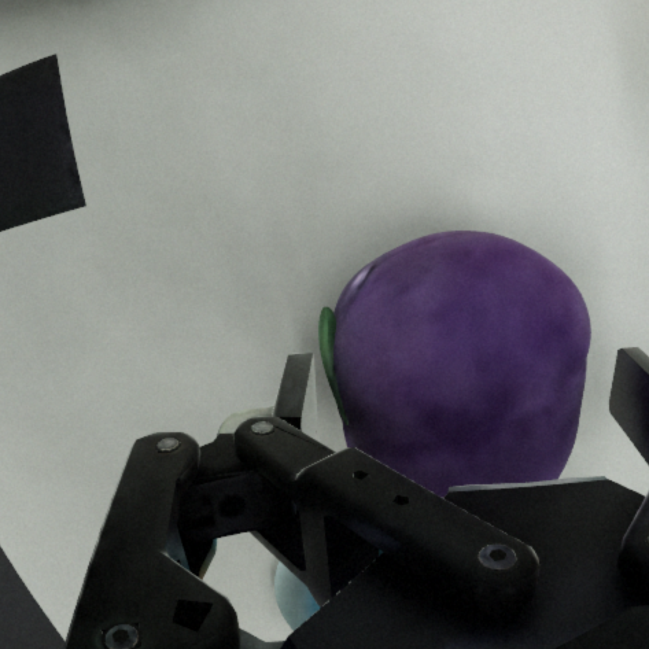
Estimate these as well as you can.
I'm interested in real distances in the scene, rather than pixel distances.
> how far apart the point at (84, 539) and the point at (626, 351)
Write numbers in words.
two hundred eighteen millimetres
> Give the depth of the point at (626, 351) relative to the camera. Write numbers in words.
one hundred forty-five millimetres
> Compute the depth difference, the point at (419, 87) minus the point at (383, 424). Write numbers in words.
twenty-six millimetres
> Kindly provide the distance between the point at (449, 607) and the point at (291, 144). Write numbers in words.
one hundred thirty-two millimetres
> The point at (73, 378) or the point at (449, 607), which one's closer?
the point at (449, 607)
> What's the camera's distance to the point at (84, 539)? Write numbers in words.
two hundred twenty-two millimetres
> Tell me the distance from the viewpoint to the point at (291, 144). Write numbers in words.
one hundred sixty-three millimetres
